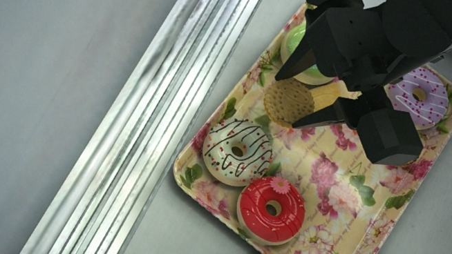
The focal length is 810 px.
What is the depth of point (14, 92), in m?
0.388
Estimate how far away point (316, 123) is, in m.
0.731
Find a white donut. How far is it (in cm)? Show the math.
Position in the image: (231, 133)
Edges: (211, 173), (262, 130)
Size in pixels = sqrt((262 - 211)^2 + (173 - 130)^2) = 67 px
Physical size: about 6.8 cm
Depth = focal length * physical size / size in pixels = 810 * 6.8 / 67 = 82.2 cm
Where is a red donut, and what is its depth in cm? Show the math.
Position in the image: (278, 229)
Edges: (246, 186), (295, 235)
Size in pixels = sqrt((295 - 246)^2 + (235 - 186)^2) = 69 px
Physical size: about 6.6 cm
Depth = focal length * physical size / size in pixels = 810 * 6.6 / 69 = 77.5 cm
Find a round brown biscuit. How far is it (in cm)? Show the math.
Position in the image: (286, 110)
Edges: (268, 115), (306, 87)
Size in pixels = sqrt((306 - 268)^2 + (115 - 87)^2) = 47 px
Physical size: about 4.7 cm
Depth = focal length * physical size / size in pixels = 810 * 4.7 / 47 = 81.0 cm
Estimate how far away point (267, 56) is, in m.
0.868
